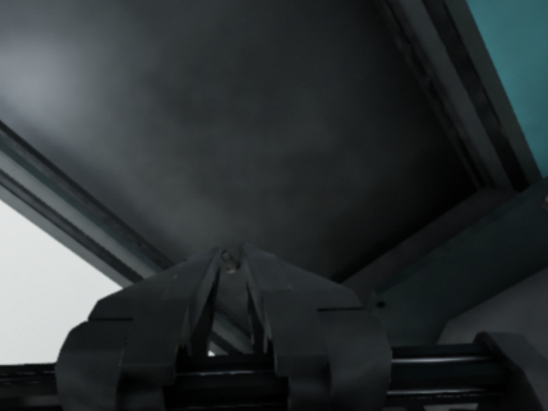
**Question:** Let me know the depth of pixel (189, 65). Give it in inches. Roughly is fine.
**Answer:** About 6 inches.

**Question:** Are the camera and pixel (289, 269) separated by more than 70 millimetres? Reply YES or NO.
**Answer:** YES.

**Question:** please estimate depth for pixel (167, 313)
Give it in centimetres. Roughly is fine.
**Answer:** About 8 centimetres.

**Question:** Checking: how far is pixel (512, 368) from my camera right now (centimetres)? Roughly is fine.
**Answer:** About 8 centimetres.

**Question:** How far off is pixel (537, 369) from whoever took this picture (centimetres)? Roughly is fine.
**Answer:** About 8 centimetres.

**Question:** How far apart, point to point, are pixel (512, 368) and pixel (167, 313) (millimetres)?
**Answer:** About 81 millimetres.

